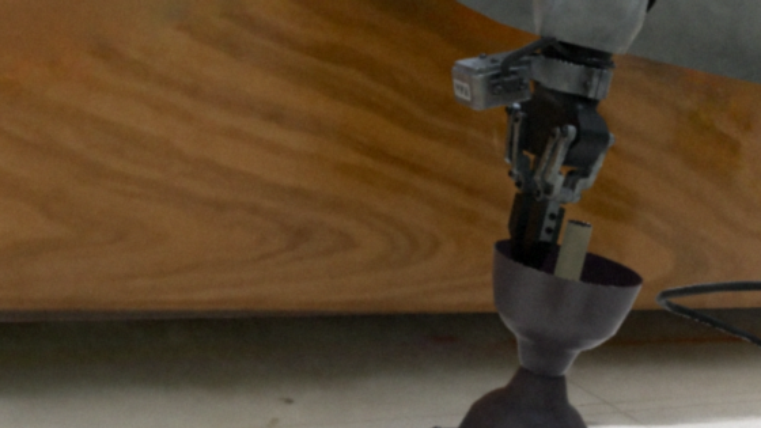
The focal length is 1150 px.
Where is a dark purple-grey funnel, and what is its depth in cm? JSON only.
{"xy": [580, 318], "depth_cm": 77.8}
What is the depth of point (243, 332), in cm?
119.3
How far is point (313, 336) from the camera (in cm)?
123.2
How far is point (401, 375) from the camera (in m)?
1.177
